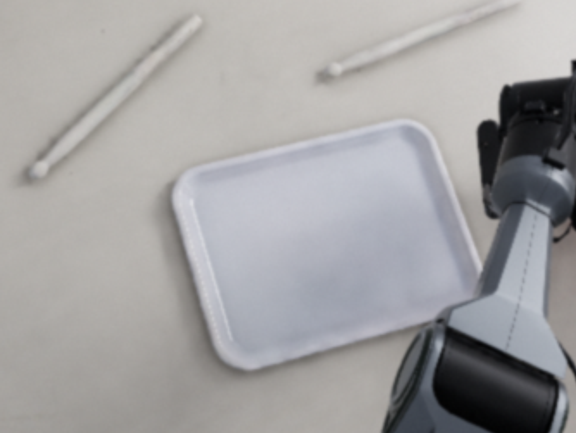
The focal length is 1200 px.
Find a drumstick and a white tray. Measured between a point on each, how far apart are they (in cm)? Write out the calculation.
Drumstick: at (126, 88), depth ≈ 112.8 cm
White tray: at (321, 264), depth ≈ 110.2 cm
Gap across the image ≈ 24.5 cm
Depth gap = 112.8 - 110.2 = 2.6 cm
Straight-line distance = √(gap across the image² + depth gap²) = √(24.5² + 2.6²) = 24.6 cm
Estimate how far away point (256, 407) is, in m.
1.048
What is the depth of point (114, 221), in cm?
109.2
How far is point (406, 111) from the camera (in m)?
1.176
